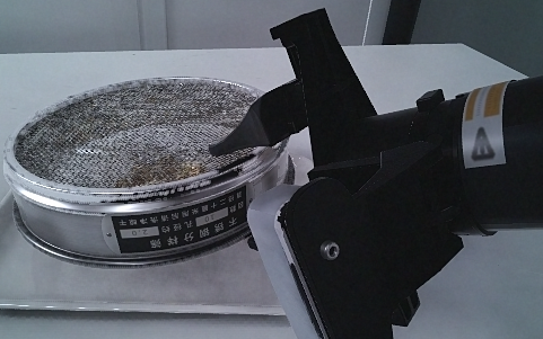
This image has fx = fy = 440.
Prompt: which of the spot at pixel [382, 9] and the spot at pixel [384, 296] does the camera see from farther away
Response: the spot at pixel [382, 9]

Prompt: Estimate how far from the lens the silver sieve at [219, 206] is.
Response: 24.9 centimetres

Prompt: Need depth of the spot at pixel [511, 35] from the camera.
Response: 145.4 centimetres

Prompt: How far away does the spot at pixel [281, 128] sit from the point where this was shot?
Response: 21.0 centimetres

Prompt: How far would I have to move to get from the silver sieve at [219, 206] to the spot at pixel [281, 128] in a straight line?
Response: 6.6 centimetres

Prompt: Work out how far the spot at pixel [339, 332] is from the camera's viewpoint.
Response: 14.0 centimetres

